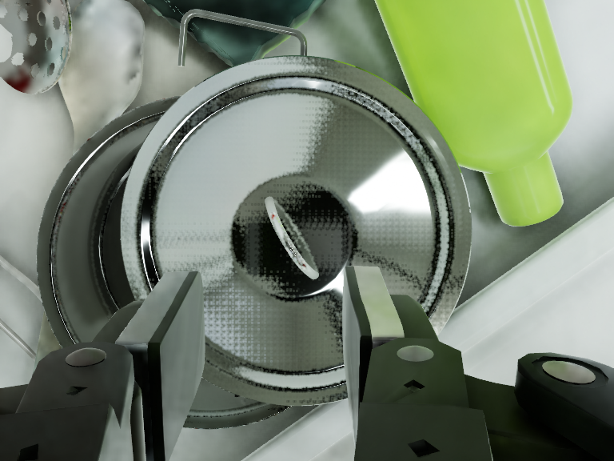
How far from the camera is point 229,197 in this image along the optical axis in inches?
7.00

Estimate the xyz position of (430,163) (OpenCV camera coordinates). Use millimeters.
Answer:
(34, -18, 176)

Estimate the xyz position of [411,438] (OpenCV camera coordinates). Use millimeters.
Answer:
(10, 19, 60)

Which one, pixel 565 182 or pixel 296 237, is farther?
pixel 565 182

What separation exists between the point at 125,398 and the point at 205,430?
0.523 ft

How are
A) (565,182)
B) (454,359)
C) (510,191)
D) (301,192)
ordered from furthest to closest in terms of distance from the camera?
(565,182), (510,191), (301,192), (454,359)

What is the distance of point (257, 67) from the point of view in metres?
0.176

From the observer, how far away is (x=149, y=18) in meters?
0.214

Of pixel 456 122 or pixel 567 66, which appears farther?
pixel 567 66

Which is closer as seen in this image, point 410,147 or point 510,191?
point 410,147

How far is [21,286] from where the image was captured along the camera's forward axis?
223 millimetres

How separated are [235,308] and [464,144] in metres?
0.083

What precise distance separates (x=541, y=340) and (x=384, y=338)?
5.63 inches

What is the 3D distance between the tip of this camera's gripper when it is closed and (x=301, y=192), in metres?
0.050

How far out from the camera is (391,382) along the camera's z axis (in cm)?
8.0

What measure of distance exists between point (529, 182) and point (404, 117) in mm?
49

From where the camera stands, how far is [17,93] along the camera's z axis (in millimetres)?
217

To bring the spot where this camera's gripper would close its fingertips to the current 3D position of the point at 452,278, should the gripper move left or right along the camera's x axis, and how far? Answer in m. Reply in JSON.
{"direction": "right", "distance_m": 0.047}

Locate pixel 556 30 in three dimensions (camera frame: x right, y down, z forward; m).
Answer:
(0.082, -0.066, 0.215)

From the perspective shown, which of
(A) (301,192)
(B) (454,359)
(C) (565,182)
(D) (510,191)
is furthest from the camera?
(C) (565,182)

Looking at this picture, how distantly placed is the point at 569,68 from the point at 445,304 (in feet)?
0.315

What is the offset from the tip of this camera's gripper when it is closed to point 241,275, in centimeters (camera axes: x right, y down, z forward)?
(-1.1, -0.3, 4.7)

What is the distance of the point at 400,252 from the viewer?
7.05 inches

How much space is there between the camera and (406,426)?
62 millimetres

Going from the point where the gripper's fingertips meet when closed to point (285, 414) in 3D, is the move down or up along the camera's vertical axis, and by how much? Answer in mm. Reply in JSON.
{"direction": "down", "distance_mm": 49}

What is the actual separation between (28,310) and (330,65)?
0.442ft

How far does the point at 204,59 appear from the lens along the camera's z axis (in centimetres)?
21.6
